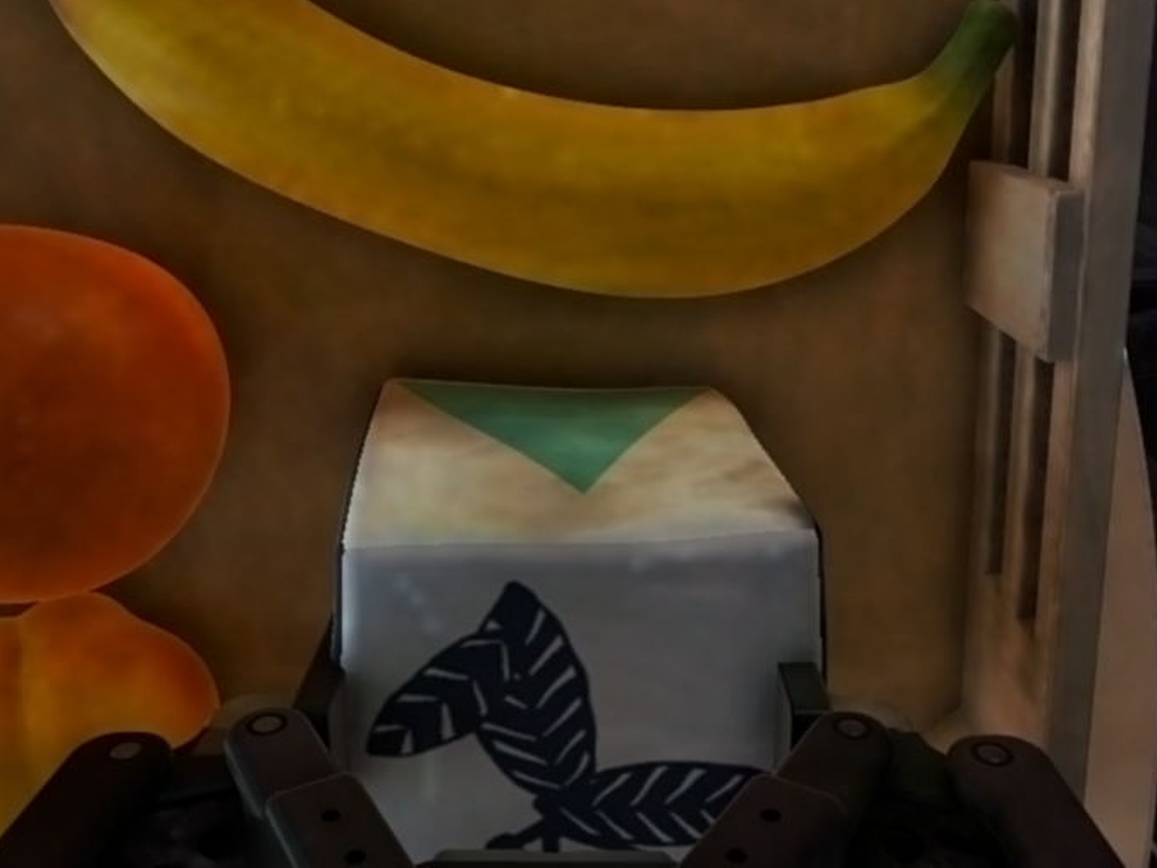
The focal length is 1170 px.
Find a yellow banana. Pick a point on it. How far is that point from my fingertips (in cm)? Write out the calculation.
Where the fingertips would meet: pixel (567, 623), depth: about 22.1 cm
Yellow banana: pixel (296, 79), depth: about 20.5 cm
Forward = object depth - fingertip depth = 20.5 - 22.1 = -1.6 cm
Right of the fingertips: about -4.7 cm
Down from the fingertips: about -9.9 cm
Total distance = sqrt(forward^2 + right^2 + down^2) = sqrt((-1.6)^2 + (-4.7)^2 + (-9.9)^2) = 11.1 cm
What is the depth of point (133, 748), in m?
0.162
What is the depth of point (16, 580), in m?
0.205
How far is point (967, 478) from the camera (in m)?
0.266
